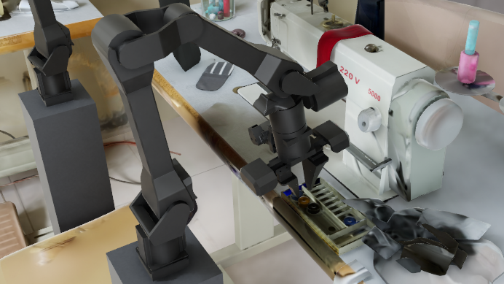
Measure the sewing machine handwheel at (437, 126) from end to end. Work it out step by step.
True size ≈ 8.5 cm
Edge pixels: (424, 147), (454, 102)
Apparent size = √((454 - 424)² + (147 - 102)²) = 54 px
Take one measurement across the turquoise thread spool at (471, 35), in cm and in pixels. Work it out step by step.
True size ≈ 6.7 cm
Edge pixels: (469, 54), (474, 20)
Apparent size = √((474 - 469)² + (54 - 20)²) = 34 px
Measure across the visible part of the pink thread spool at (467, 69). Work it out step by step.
True size ≈ 6.0 cm
Edge pixels: (465, 83), (470, 54)
Apparent size = √((470 - 465)² + (83 - 54)²) = 29 px
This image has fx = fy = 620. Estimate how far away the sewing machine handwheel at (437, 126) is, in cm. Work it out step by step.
Distance = focal length × true size / apparent size = 620 × 8.5 / 54 = 97.6 cm
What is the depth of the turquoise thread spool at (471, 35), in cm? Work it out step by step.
Distance = focal length × true size / apparent size = 620 × 6.7 / 34 = 122.2 cm
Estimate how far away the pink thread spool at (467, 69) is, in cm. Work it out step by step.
Distance = focal length × true size / apparent size = 620 × 6.0 / 29 = 128.3 cm
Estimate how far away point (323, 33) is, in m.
1.164
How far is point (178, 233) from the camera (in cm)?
92.3
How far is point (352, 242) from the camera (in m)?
1.005
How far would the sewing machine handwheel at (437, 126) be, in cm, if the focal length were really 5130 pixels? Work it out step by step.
Distance = focal length × true size / apparent size = 5130 × 8.5 / 54 = 807.5 cm
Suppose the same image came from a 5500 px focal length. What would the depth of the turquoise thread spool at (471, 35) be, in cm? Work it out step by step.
Distance = focal length × true size / apparent size = 5500 × 6.7 / 34 = 1083.8 cm
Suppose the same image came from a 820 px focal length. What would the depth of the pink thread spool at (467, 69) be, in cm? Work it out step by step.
Distance = focal length × true size / apparent size = 820 × 6.0 / 29 = 169.7 cm
